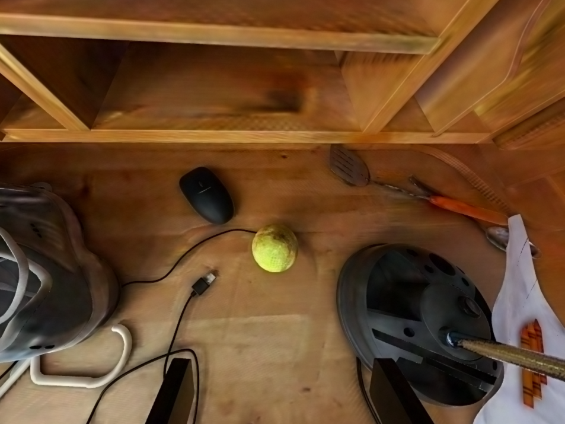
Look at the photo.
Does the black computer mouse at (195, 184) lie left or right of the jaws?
Left
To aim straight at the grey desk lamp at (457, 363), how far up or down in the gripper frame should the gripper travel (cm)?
Down by 15.9 cm
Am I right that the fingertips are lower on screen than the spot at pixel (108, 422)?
No
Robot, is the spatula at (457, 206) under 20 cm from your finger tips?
No
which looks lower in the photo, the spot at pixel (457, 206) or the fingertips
The fingertips
